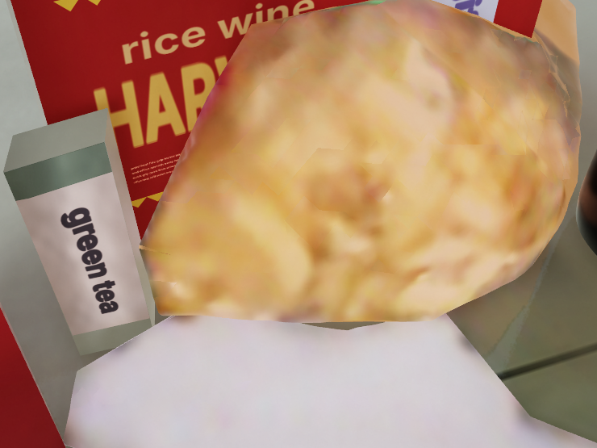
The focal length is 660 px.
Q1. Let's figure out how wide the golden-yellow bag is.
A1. About 6.3 inches.

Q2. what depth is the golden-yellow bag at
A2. Estimated at 11.9 inches.

